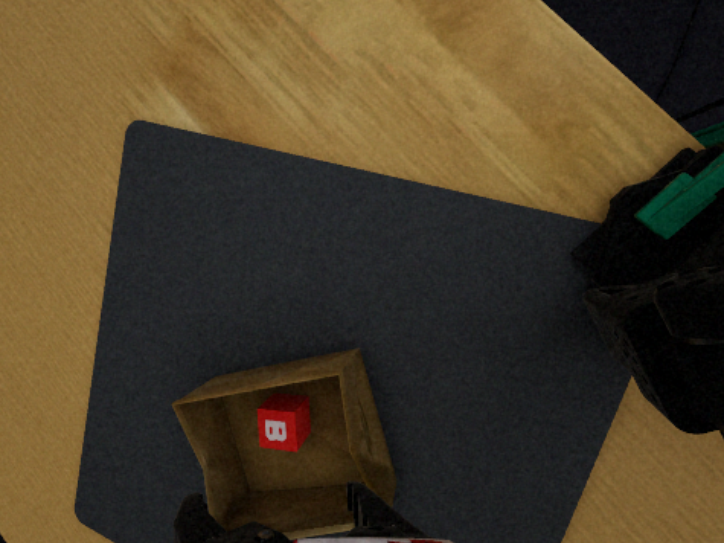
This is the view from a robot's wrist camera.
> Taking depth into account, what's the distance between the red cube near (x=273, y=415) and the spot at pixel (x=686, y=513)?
10.2 inches
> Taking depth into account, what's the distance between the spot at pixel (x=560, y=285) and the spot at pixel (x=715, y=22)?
36.9 inches
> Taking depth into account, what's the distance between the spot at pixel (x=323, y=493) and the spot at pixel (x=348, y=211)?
8.2 inches
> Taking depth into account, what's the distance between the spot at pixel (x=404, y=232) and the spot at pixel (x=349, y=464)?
7.0 inches
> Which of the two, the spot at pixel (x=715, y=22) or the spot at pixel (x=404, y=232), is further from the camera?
the spot at pixel (x=715, y=22)
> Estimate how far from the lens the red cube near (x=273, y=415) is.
11.2 inches
